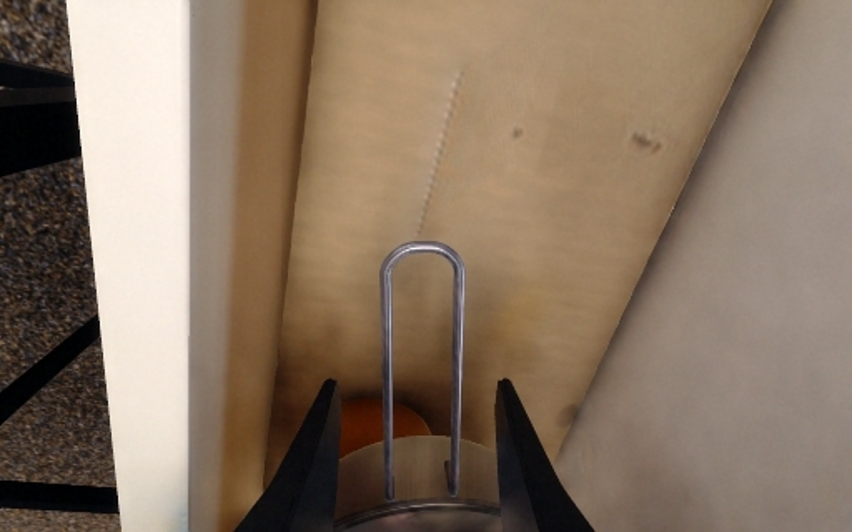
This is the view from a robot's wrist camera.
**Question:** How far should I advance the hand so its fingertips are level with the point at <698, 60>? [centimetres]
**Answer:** Around 8.2 cm.

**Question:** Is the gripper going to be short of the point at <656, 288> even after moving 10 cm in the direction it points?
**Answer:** No.

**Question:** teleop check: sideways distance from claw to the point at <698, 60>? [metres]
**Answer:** Right by 0.096 m.

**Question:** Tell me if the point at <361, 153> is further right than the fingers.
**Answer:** No.

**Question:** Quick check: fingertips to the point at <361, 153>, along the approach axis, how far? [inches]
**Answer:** Around 2.4 in.

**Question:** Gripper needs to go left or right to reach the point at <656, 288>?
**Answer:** Right.

